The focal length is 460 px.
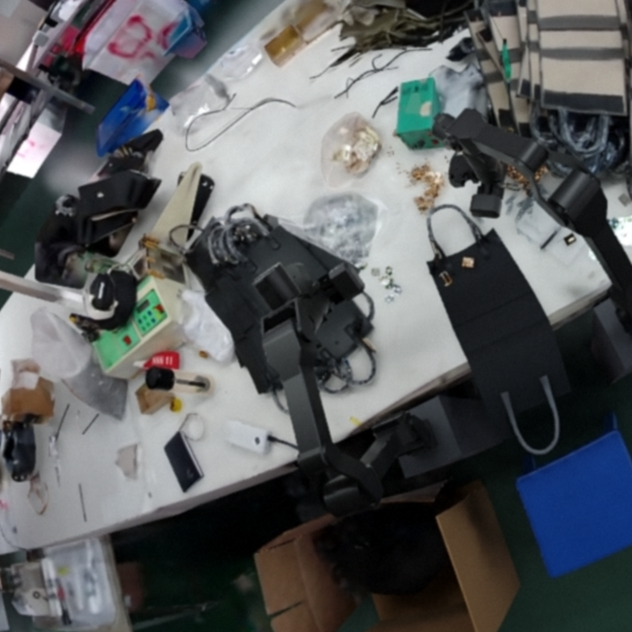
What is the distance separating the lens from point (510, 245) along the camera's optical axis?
93.2 centimetres

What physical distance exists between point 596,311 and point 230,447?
998 millimetres

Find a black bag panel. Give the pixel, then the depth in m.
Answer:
(509, 315), 0.905 m

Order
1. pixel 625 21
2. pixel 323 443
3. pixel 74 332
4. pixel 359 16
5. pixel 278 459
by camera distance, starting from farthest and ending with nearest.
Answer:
pixel 74 332 > pixel 359 16 > pixel 278 459 > pixel 625 21 > pixel 323 443

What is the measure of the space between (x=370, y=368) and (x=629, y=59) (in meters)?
0.91

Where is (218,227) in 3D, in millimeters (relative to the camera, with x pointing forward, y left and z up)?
(1278, 278, 255)

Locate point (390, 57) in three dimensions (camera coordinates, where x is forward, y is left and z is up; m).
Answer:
(1.209, -0.235, 0.769)

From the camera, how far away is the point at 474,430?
1.08 metres

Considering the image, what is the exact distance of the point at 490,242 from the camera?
0.95m

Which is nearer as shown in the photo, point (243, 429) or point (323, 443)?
point (323, 443)

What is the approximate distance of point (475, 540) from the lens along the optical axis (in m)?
1.19

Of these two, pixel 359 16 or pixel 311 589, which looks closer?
pixel 359 16

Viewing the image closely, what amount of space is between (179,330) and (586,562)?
51.92 inches

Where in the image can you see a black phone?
(174,449)

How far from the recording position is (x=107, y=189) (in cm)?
155.1

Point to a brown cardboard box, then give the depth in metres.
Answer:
(421, 594), 1.520 metres

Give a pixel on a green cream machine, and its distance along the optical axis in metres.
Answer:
(137, 338), 1.364 metres

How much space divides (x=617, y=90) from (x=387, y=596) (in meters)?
1.82

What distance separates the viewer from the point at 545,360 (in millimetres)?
846

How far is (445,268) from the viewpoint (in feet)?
3.29

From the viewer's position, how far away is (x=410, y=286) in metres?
1.05
